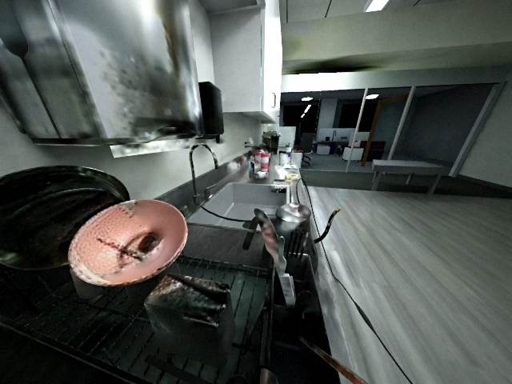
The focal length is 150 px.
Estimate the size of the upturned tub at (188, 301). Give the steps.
Real size ≈ 12.8 cm
Edge pixels: (144, 305), (235, 329)
Size in pixels = √((235 − 144)² + (329 − 305)²) = 94 px
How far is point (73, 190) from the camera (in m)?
0.211
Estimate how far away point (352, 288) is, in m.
1.228
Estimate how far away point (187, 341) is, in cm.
18.6
